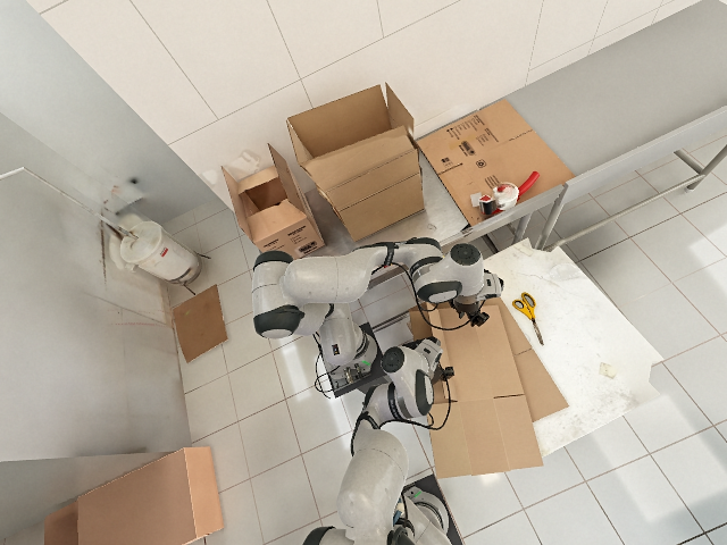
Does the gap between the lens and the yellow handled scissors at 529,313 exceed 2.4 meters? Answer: no
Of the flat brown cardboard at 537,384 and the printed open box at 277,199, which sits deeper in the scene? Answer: the printed open box
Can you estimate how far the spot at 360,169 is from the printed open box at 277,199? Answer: 0.60 meters
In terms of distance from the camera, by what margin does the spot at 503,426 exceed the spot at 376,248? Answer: 0.30 meters
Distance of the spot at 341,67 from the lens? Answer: 1.29 meters
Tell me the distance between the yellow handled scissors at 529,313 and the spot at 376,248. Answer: 0.79 meters
